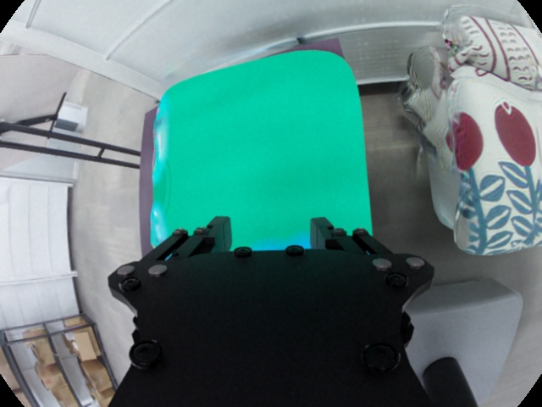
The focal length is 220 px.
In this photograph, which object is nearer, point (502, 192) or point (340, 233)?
point (340, 233)

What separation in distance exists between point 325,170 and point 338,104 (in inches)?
3.10

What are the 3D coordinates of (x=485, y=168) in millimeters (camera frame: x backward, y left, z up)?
(-296, -442, 72)

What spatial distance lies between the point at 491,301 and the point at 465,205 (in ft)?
1.14

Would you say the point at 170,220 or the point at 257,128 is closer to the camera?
the point at 257,128

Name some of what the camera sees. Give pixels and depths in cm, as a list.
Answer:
- striped cushion (466, 55): 26.1 cm

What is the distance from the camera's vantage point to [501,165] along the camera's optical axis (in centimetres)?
26.7

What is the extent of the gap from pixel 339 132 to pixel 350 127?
0.01 metres

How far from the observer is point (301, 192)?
0.758ft

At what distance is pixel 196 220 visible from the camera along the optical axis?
0.29 m

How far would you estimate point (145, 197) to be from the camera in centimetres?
37.0

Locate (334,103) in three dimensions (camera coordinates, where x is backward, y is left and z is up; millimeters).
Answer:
(-225, -71, 112)

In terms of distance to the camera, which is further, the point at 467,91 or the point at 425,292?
the point at 425,292

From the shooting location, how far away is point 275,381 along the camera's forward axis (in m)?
0.02

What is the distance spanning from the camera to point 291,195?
0.23 m

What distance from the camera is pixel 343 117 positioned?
0.725 ft

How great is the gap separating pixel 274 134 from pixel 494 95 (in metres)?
0.51

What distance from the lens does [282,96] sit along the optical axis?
0.24 meters
